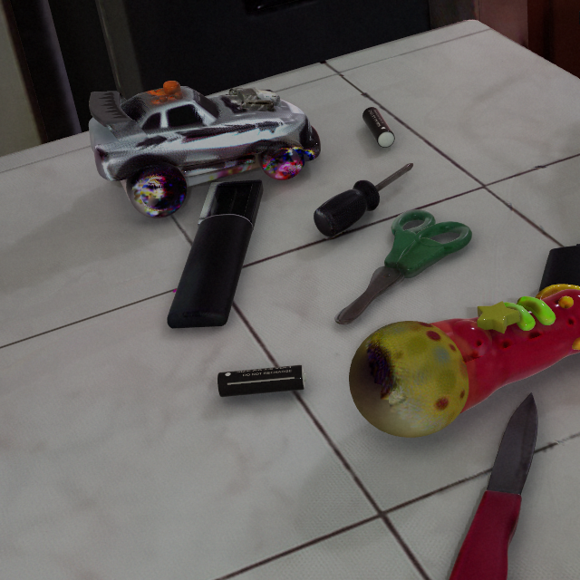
- From the viewpoint of this shot, is the surface at (372, 260) under 70 inches away? Answer yes or no.
- Yes
- Okay, the silver toy car @ (182, 124) versus the red toy @ (440, 370): which one's closer to the camera?
- The red toy
- What depth does the camera see the black stubby screwdriver @ (343, 215) at, in inches?
- 31.1 inches
- Does the gap between the lens and the green handled scissors @ (414, 252) exceed 20 inches? Answer yes or no.
- Yes
- Is the distance from the camera to the black battery @ (374, 120) smaller than the distance from the camera to the red handled paring knife @ (507, 486)? Answer yes or no.
- No
- In this image, which is closer: the surface at (268, 323) or the surface at (285, 64)?
- The surface at (268, 323)
- how far the black battery @ (374, 120) from the green handled scissors @ (414, 252)
In inches, please.
- 7.4 inches
- depth of the surface at (534, 525)
In inches, please.
- 21.9 inches
